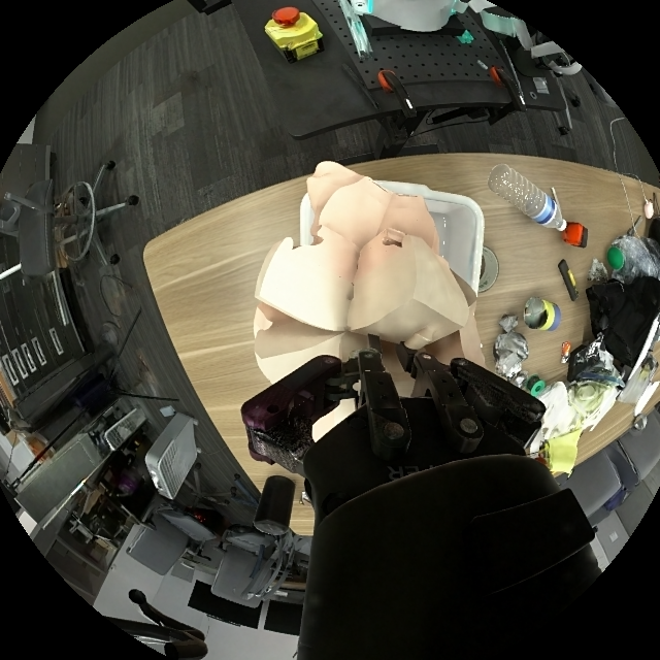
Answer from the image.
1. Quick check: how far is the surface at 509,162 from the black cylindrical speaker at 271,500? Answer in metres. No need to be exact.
roughly 0.98m
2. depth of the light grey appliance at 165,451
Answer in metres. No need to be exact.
roughly 1.17m
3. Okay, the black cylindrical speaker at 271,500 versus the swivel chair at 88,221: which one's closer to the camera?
the black cylindrical speaker
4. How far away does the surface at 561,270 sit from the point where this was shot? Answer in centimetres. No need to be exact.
roughly 38cm
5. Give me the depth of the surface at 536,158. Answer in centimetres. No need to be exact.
roughly 31cm
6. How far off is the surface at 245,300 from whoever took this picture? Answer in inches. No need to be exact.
roughly 18in
